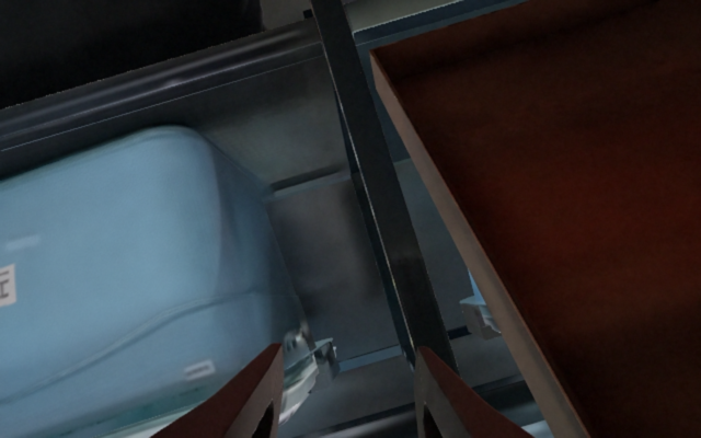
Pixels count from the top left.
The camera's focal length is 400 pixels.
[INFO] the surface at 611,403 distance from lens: 12.9 centimetres
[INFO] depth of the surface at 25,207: 36.3 centimetres
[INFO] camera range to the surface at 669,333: 14.0 centimetres
